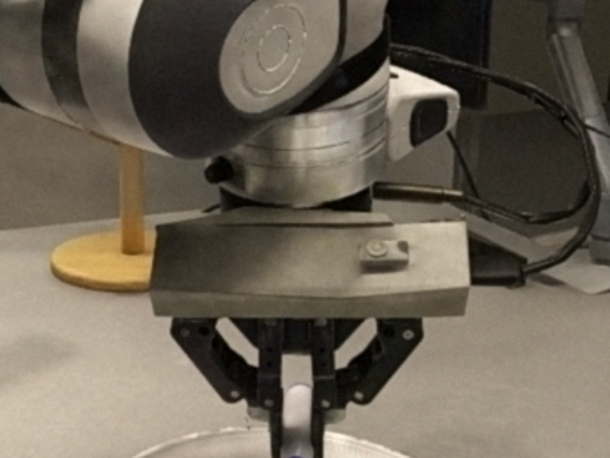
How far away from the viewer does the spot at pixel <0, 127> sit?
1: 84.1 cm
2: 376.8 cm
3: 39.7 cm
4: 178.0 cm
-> 4
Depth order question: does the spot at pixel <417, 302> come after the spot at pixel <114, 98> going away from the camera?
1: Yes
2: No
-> 1
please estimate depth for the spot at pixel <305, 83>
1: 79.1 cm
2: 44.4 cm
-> 2
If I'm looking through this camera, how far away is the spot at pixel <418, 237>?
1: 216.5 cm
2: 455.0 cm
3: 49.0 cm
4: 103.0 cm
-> 3
